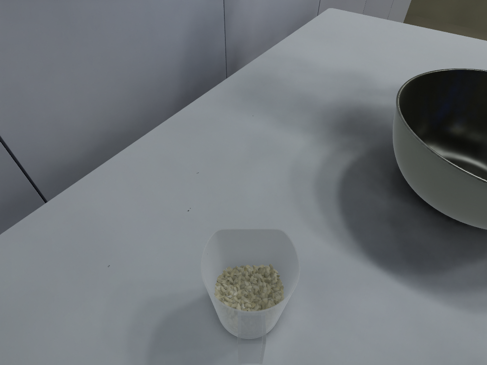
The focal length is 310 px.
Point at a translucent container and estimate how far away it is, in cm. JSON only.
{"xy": [233, 270], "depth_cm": 26.3}
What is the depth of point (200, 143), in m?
0.420
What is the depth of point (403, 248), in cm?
31.0
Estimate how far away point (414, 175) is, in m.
0.308
